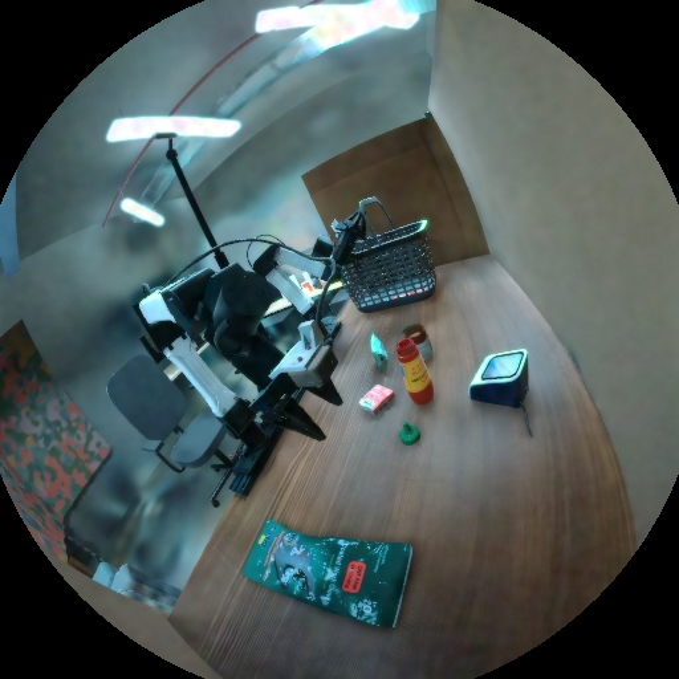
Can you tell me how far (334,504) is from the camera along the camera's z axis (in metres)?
0.400

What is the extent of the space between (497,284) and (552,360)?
1.503ft

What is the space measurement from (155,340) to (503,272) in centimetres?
114.8

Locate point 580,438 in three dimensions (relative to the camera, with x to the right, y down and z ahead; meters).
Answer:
(0.401, 0.164, 0.258)

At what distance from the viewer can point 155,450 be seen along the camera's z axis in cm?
97.9

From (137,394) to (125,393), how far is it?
3.50 inches

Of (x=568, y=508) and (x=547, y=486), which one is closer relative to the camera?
(x=568, y=508)

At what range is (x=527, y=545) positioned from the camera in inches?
7.39

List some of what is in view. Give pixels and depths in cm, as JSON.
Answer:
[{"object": "pink tissue pack", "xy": [379, 401], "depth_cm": 56.2}, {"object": "plastic basket", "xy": [373, 307], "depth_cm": 102.7}, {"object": "white electronic gadget", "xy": [500, 385], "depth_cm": 37.4}]

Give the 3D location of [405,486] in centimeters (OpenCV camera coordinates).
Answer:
(11.4, 25.5, 37.7)

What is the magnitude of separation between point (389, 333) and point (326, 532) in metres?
0.649

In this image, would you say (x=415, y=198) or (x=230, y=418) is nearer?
(x=230, y=418)

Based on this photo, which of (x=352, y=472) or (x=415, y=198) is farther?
(x=415, y=198)

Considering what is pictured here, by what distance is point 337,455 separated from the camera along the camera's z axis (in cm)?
50.7

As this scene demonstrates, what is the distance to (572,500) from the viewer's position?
0.195 meters

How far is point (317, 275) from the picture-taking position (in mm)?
846

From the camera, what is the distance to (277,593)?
0.856 feet

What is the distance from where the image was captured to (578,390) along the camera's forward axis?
322 millimetres
